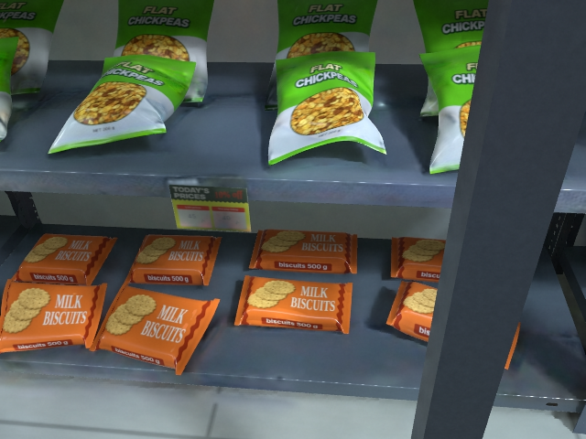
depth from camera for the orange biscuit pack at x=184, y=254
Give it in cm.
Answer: approx. 109.3 centimeters
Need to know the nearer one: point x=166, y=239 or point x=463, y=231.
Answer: point x=463, y=231
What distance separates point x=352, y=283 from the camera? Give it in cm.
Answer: approx. 105.0 centimeters
